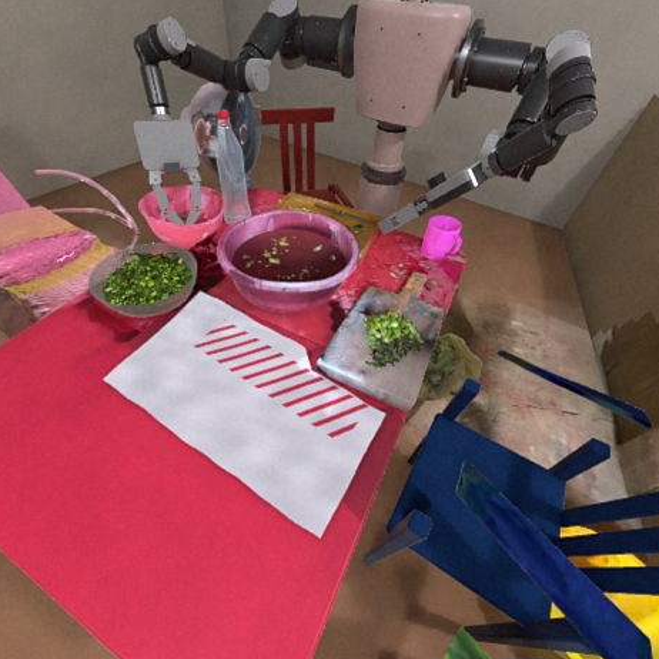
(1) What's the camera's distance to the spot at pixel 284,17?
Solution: Estimated at 100 cm.
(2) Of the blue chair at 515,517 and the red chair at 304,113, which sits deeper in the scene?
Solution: The red chair is further.
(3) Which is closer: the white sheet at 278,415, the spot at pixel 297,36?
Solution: The white sheet at 278,415 is nearer.
